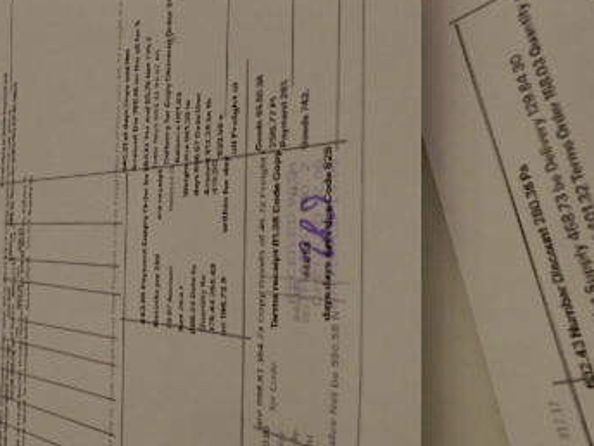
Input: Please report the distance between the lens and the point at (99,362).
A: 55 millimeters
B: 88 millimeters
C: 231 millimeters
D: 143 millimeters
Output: D
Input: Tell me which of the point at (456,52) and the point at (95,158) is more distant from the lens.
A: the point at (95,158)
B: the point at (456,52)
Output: A
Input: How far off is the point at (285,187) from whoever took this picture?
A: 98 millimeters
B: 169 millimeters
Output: A
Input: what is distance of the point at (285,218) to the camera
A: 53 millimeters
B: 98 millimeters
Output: B
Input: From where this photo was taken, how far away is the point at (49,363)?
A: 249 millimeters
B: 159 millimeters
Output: B
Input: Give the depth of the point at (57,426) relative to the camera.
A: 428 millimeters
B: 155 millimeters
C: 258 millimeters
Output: B
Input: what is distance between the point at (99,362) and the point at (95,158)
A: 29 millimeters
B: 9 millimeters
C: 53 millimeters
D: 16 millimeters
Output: C
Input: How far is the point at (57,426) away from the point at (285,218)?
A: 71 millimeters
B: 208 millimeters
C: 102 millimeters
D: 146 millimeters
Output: C
